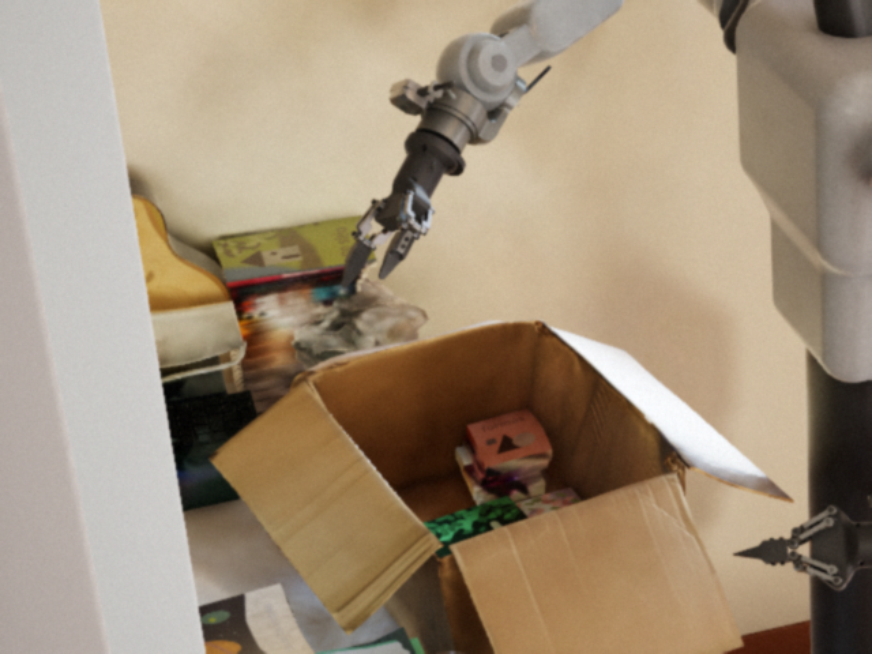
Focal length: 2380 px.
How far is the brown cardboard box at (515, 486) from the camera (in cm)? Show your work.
Physical size ≈ 63.7 cm
Edges: (231, 486), (776, 486)
Apparent size = 776 − 231 = 545 px
Depth = focal length × physical size ÷ apparent size = 2380 × 63.7 ÷ 545 = 278.2 cm
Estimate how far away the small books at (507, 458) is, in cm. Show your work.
Physical size ≈ 12.4 cm
Edges: (460, 470), (551, 447)
Apparent size = √((551 − 460)² + (470 − 447)²) = 94 px
Depth = focal length × physical size ÷ apparent size = 2380 × 12.4 ÷ 94 = 314.0 cm
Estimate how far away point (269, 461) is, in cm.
282.5
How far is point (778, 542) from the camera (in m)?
2.62
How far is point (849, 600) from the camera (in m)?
2.81
